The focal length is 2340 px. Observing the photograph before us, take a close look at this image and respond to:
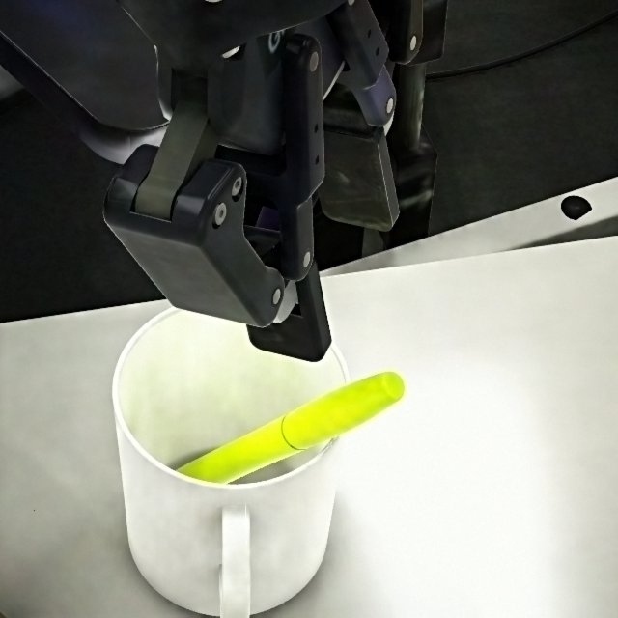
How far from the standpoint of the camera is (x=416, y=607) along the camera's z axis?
2.465ft

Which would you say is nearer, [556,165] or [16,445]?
[16,445]

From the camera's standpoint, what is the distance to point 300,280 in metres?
0.604

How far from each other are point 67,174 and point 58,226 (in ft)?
0.218

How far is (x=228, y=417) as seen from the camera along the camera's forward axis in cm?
77.0

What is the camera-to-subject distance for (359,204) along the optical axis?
653 millimetres

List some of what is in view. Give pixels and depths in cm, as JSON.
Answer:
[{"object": "yellow-green pen", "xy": [238, 452], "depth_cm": 71.6}]

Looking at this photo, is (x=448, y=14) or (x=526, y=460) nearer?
(x=526, y=460)

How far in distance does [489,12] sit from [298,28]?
6.175 ft

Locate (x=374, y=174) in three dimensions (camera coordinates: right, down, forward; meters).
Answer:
(0.018, -0.037, 0.640)

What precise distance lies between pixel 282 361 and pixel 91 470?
8.3 cm

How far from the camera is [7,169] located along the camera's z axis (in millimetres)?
2259

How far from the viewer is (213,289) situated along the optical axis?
0.563 m

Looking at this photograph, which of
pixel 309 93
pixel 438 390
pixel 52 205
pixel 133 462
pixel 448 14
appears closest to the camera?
pixel 309 93

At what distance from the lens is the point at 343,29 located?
57.9 centimetres

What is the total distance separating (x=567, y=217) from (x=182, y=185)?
423 millimetres

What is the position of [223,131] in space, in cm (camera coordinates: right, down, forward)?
(-2.0, -4.1, 54.7)

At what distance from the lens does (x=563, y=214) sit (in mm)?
942
